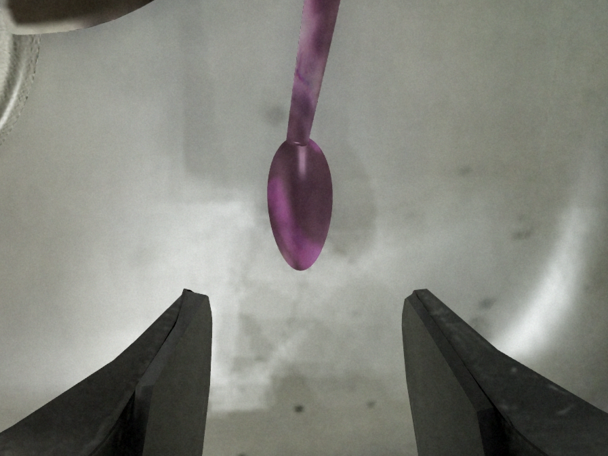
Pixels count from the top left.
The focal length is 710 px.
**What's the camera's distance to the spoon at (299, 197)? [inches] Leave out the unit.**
8.0

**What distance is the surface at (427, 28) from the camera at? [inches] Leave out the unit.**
7.5

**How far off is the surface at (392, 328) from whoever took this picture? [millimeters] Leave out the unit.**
220

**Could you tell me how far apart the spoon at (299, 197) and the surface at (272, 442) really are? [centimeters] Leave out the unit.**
8.3

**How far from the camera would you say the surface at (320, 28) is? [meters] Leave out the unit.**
0.186

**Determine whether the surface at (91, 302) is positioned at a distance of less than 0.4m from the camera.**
Yes

